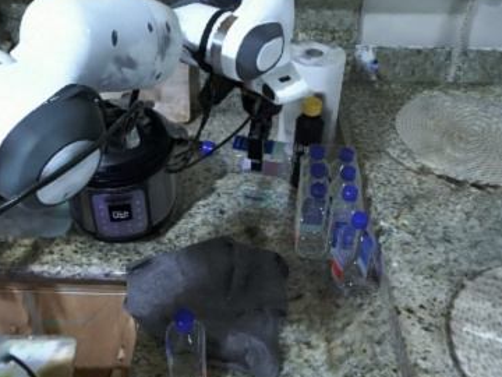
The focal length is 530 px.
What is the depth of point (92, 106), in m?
0.478
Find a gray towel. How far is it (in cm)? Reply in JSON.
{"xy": [219, 272], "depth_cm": 105.3}
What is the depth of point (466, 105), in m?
1.400
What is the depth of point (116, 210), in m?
1.062
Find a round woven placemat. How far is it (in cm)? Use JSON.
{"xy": [499, 144], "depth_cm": 125.8}
